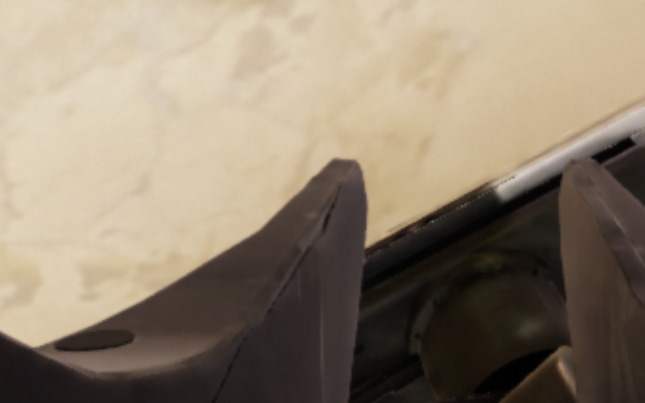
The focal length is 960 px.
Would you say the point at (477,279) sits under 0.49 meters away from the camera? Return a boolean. true
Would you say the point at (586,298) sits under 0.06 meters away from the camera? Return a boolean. false
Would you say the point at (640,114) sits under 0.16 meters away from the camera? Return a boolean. false
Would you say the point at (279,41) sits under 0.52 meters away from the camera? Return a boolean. true
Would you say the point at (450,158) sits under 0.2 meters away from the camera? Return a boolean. false
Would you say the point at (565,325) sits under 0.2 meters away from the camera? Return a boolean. false
